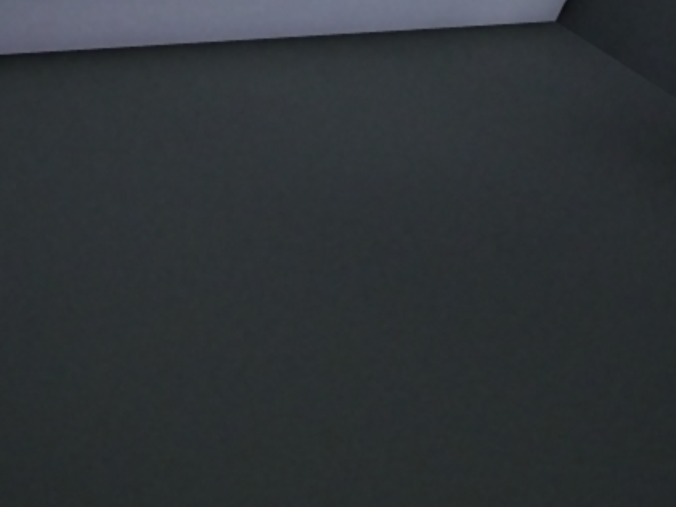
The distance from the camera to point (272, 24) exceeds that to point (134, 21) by 32 mm.
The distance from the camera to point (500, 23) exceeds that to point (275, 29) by 77 mm.
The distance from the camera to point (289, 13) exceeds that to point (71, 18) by 45 mm.
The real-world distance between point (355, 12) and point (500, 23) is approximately 101 mm.
